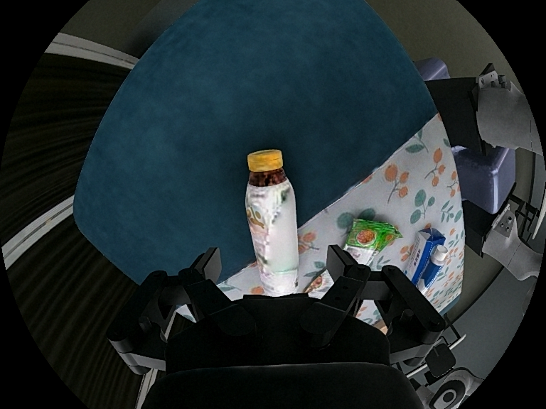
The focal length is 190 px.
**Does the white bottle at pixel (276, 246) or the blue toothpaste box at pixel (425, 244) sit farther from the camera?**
the blue toothpaste box

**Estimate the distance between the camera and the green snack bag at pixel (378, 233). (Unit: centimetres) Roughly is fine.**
~28 centimeters

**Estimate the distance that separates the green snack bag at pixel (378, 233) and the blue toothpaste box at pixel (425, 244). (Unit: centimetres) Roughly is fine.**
~13 centimeters

